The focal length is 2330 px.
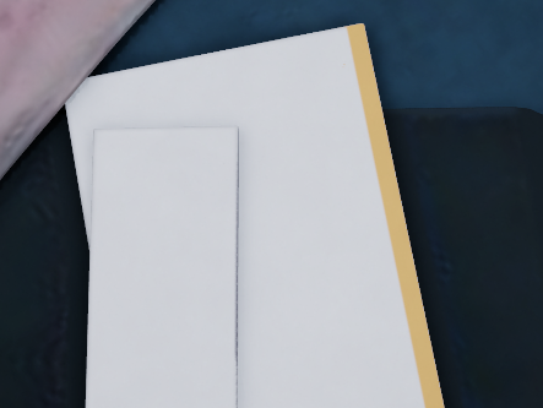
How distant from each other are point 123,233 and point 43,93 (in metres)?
0.077

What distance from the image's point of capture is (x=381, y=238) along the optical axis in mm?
1088

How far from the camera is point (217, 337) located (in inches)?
42.35

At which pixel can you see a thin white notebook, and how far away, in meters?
(322,327), 1.079 meters

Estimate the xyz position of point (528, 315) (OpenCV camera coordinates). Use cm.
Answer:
(12.0, 5.2, 108.5)

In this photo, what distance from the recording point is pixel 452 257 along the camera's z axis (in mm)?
1092

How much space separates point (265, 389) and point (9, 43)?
0.204 meters

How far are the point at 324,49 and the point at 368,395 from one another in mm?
168

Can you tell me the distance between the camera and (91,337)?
1078 mm

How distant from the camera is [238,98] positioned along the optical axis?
110.7 cm

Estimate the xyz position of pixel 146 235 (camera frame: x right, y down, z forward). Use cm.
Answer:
(-5.8, 1.5, 108.9)

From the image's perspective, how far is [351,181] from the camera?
1095 mm

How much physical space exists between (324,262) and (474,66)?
12.2 cm

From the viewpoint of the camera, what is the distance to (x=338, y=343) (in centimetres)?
107.7

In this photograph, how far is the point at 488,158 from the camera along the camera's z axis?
1.103 m
